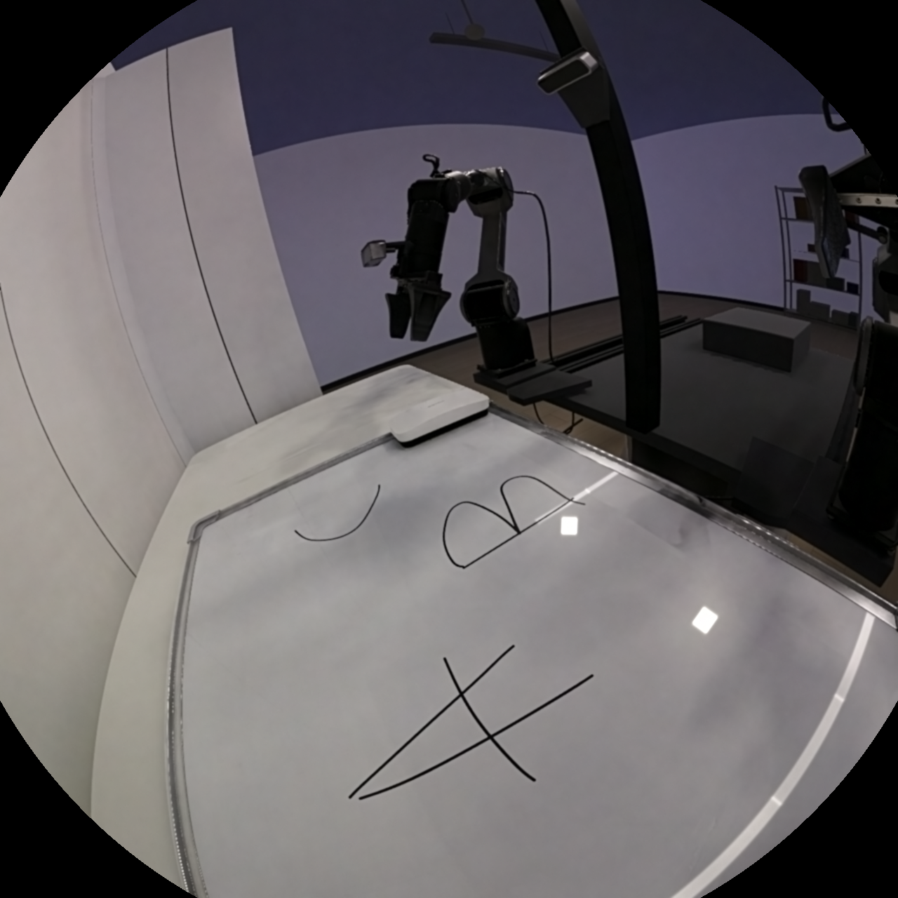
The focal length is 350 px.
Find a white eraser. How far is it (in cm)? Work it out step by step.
Location: (450, 411)
Edges: (393, 435), (486, 395)
Size in pixels = √((486 - 393)² + (435 - 395)²) = 101 px
Actual size ≈ 13.1 cm
Depth = focal length × actual size / size in pixels = 350 × 13.1 / 101 = 45.4 cm
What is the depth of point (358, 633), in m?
0.210
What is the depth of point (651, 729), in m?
0.112
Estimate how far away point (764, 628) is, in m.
0.127
